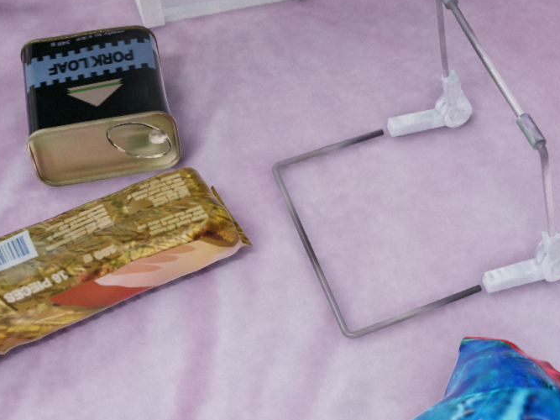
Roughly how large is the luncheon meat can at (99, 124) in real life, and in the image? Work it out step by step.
Real size ≈ 10.3 cm
Opposite edges: (85, 31), (108, 178)
Apparent size = √((108 - 85)² + (178 - 31)²) = 149 px
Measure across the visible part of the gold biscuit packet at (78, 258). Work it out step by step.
Real size ≈ 6.1 cm
Opposite edges: (58, 215), (102, 309)
Apparent size = √((102 - 58)² + (309 - 215)²) = 104 px
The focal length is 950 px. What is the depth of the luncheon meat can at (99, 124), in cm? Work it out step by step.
Depth = focal length × real size / apparent size = 950 × 10.3 / 149 = 65.7 cm
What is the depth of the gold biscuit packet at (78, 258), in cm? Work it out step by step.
Depth = focal length × real size / apparent size = 950 × 6.1 / 104 = 55.7 cm
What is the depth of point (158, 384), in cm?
55.0
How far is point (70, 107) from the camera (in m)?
0.603
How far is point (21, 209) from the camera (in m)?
0.616
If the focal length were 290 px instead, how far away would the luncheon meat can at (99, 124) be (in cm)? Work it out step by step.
Depth = focal length × real size / apparent size = 290 × 10.3 / 149 = 20.0 cm
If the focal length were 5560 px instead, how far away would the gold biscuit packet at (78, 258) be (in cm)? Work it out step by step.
Depth = focal length × real size / apparent size = 5560 × 6.1 / 104 = 326.1 cm
